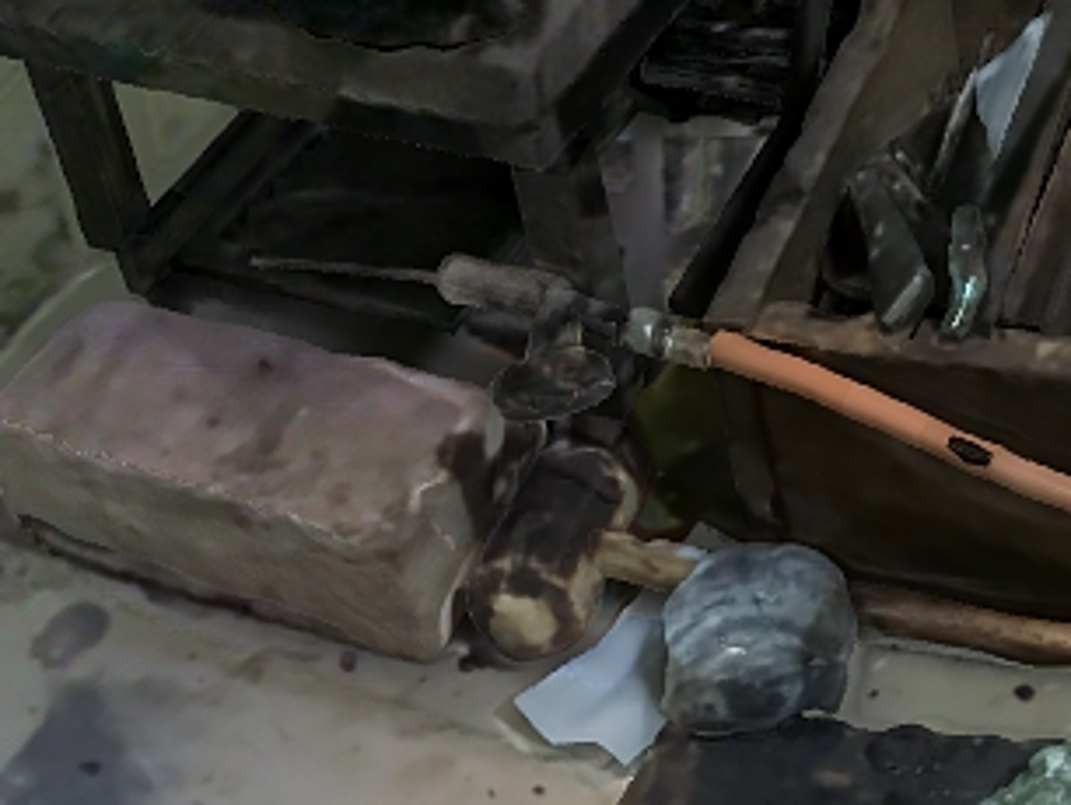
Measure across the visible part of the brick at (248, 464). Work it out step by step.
Actual span ~ 12.2 cm
Opposite edges: (203, 583), (296, 340)
Span in pixels = sqrt((296 - 203)**2 + (583 - 340)**2) = 260 px
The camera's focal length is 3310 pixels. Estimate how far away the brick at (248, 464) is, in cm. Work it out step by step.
Distance from the camera = focal length * actual span / span in pixels = 3310 * 12.2 / 260 = 155.3 cm
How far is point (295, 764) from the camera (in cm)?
148.7
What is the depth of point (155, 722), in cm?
151.7
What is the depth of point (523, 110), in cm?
144.7
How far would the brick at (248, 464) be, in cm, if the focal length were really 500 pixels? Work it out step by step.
Distance from the camera = focal length * actual span / span in pixels = 500 * 12.2 / 260 = 23.5 cm
